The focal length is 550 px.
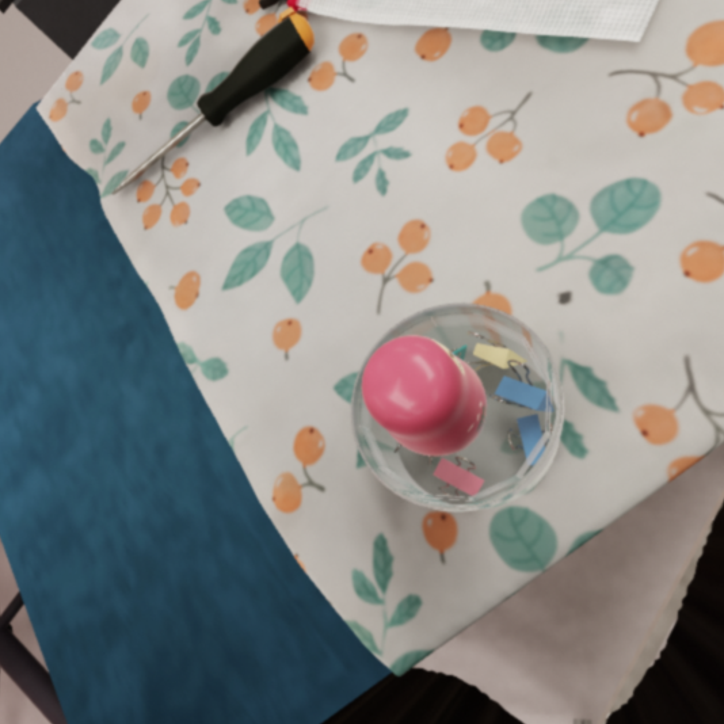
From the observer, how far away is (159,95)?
484 millimetres

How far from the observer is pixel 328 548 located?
32.4 centimetres

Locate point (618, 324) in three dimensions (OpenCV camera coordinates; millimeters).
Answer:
(136, -18, 304)

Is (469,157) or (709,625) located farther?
(709,625)

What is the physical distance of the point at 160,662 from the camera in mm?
344

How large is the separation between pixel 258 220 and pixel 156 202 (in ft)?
0.339

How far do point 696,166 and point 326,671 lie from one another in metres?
0.348

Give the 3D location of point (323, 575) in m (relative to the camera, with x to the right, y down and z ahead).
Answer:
(-0.024, 0.130, 0.320)

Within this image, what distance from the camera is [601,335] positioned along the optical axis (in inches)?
12.02

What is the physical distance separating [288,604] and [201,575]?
0.068 m

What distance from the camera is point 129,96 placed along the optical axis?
19.59 inches

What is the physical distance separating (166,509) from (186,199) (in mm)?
241

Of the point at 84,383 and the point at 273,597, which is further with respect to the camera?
the point at 84,383

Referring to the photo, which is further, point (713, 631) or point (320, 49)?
point (713, 631)

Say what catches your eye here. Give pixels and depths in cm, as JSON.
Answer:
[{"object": "black screwdriver", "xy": [252, 79], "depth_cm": 42.0}, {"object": "pink nesting doll", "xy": [430, 422], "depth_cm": 18.4}]

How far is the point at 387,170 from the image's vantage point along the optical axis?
383mm

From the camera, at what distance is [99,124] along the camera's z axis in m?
0.503

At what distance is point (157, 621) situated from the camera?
1.158 feet
